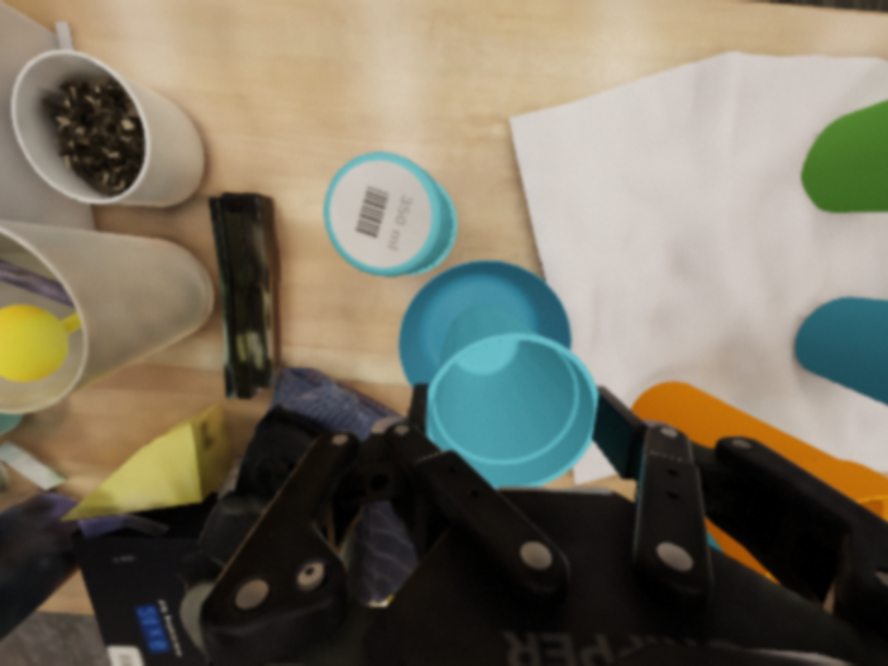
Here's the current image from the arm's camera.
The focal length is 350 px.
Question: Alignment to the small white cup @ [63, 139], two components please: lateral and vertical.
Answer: left by 26.4 cm, up by 13.0 cm

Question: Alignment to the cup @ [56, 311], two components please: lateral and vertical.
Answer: left by 29.4 cm, up by 2.3 cm

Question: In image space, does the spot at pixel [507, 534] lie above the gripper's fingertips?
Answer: no

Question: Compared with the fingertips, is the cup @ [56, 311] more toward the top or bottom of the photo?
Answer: top

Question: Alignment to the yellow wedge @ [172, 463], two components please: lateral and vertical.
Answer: left by 24.5 cm, down by 10.3 cm

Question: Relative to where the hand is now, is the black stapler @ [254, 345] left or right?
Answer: left

